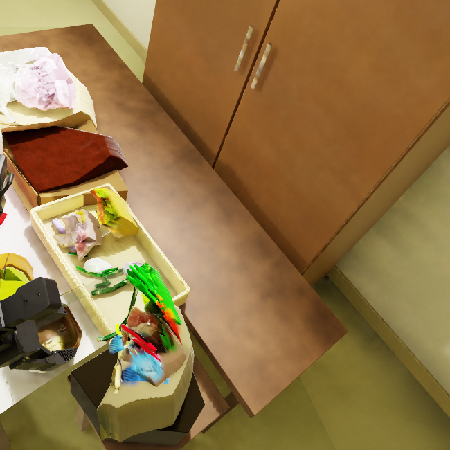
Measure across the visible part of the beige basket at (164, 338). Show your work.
Real span: about 33.0 cm
Edge pixels: (144, 431), (146, 263)
Apparent span = sqrt((146 - 144)^2 + (431 - 263)^2) = 168 px
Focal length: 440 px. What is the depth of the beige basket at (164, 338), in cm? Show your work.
Depth = focal length * real span / apparent span = 440 * 33.0 / 168 = 86.4 cm
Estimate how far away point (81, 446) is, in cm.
135.4
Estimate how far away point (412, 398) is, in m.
1.79
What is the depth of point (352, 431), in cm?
163.0
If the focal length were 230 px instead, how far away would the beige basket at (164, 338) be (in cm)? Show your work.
Depth = focal length * real span / apparent span = 230 * 33.0 / 168 = 45.2 cm
